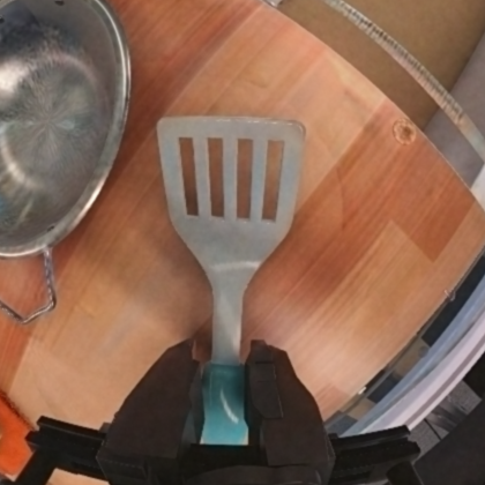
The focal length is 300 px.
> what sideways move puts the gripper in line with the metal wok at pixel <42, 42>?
3 inches to the left, more or less.
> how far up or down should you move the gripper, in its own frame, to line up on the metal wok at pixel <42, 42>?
5 inches up.
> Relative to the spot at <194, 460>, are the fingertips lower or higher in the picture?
The fingertips are higher in the picture.
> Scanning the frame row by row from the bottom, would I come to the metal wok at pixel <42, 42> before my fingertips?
No.
